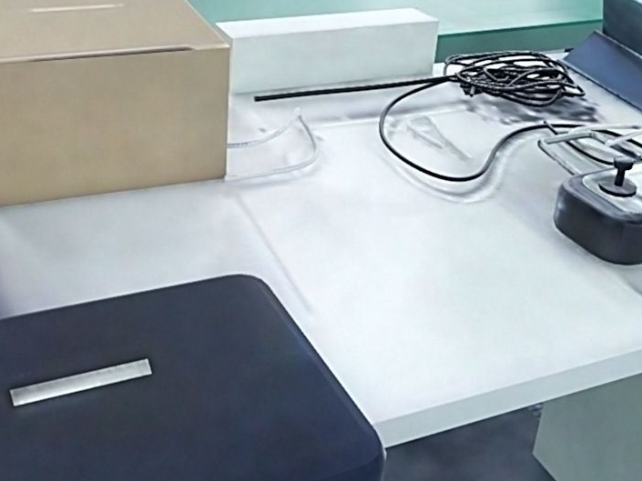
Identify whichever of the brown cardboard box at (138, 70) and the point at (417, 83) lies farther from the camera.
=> I'd go with the point at (417, 83).
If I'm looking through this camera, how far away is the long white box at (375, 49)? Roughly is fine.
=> Roughly 1.19m from the viewpoint.
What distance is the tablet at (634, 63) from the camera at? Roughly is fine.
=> Close to 1.21m.
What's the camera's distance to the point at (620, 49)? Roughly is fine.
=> Approximately 1.24m.
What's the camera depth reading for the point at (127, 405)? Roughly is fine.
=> That's 0.59m.
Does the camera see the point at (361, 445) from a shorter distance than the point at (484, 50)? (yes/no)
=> yes
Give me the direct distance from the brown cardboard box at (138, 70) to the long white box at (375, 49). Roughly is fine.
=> That's roughly 0.39m.
